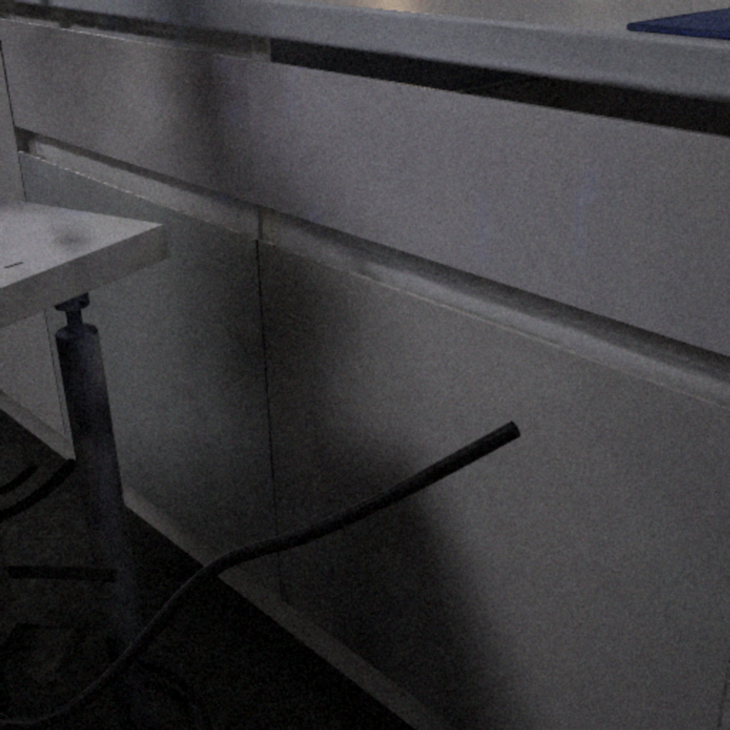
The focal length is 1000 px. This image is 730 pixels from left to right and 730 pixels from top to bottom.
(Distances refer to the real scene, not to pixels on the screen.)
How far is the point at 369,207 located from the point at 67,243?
1.017 feet

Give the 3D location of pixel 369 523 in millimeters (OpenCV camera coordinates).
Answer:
(6, 178, 1123)

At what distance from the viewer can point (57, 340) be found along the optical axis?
0.843 meters

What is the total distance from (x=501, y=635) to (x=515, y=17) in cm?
58.9

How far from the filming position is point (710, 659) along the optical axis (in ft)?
2.686

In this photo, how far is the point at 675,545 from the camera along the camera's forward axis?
81.0cm

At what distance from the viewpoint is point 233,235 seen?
45.23 inches

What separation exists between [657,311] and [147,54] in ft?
2.326

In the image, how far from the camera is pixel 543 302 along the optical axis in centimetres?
86.1

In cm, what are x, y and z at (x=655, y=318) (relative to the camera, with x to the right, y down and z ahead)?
(21.9, -3.5, 75.7)

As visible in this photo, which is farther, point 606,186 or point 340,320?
point 340,320

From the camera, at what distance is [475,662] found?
105.7 centimetres

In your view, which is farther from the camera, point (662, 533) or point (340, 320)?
point (340, 320)

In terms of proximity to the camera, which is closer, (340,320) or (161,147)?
(340,320)

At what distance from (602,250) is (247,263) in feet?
1.603

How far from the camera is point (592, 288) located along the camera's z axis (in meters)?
0.792

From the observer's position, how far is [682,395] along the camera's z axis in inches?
29.94
